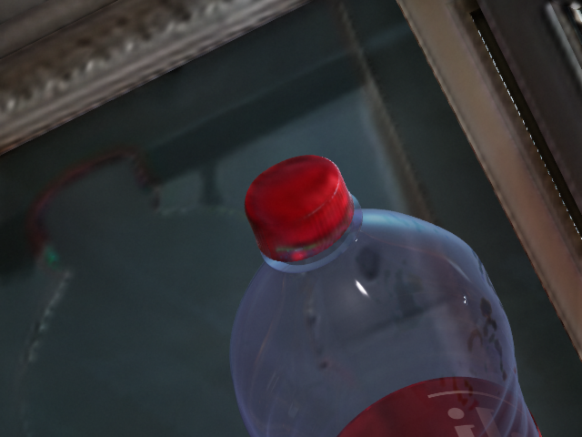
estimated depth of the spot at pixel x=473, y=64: 81.5 cm.
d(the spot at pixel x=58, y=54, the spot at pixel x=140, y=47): 2.9 cm.
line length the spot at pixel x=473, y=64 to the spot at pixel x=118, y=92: 12.6 cm.
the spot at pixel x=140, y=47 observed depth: 81.8 cm.
